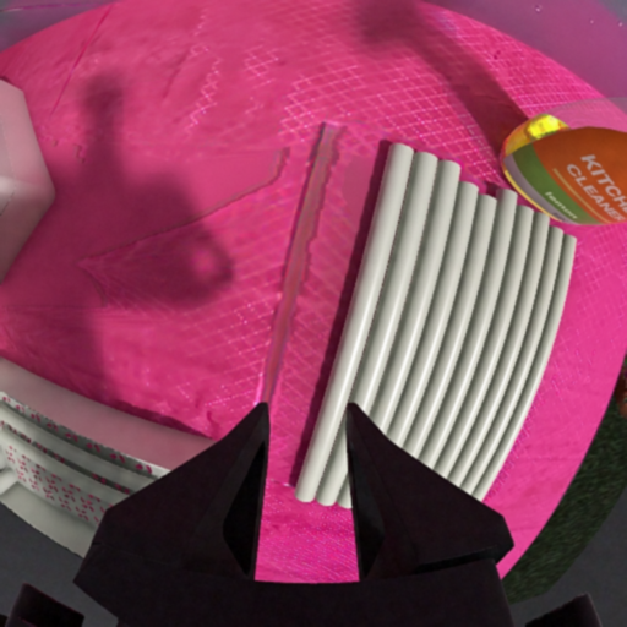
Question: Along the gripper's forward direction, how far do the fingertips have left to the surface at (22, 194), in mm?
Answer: 100 mm

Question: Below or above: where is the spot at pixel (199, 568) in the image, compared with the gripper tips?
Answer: below

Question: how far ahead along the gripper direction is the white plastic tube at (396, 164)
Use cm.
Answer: 12.1 cm

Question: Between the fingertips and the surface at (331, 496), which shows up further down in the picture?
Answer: the surface at (331, 496)

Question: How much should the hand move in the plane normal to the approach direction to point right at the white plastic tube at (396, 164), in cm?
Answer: right: 5.7 cm, up: 9.7 cm

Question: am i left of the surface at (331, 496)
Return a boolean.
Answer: true

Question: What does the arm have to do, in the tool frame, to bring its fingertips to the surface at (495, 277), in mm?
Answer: right: 133 mm, up: 26 mm, forward: 99 mm

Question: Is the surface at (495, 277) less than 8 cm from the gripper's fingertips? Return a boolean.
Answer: false

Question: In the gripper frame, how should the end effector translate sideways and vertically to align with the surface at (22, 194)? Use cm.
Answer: left: 24.2 cm, up: 10.7 cm

